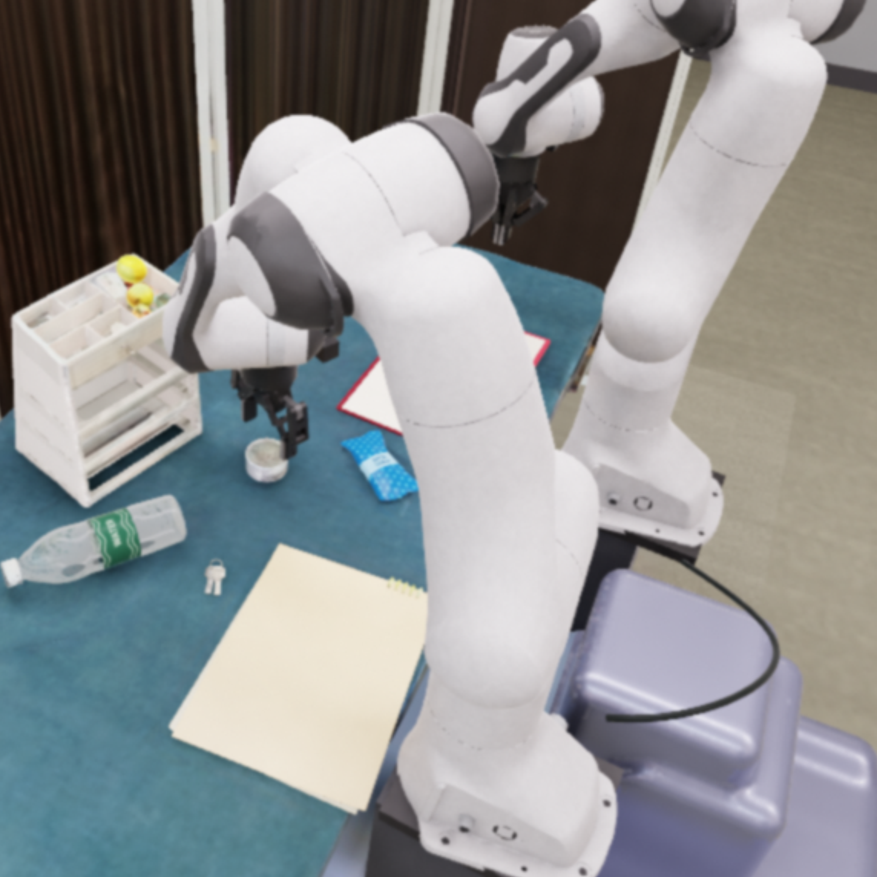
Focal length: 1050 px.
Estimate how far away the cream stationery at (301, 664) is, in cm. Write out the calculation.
Physical span ≈ 22.1 cm
Edges: (225, 632), (401, 707)
Apparent span = √((401 - 225)² + (707 - 632)²) = 191 px
Distance from the camera = focal length × physical span / apparent span = 1050 × 22.1 / 191 = 121.5 cm
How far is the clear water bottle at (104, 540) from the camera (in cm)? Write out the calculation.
Physical span ≈ 20.5 cm
Edges: (20, 569), (182, 515)
Apparent span = √((182 - 20)² + (569 - 515)²) = 171 px
Distance from the camera = focal length × physical span / apparent span = 1050 × 20.5 / 171 = 125.9 cm
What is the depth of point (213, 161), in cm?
221.9
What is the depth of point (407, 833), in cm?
105.7
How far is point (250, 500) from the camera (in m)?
1.405
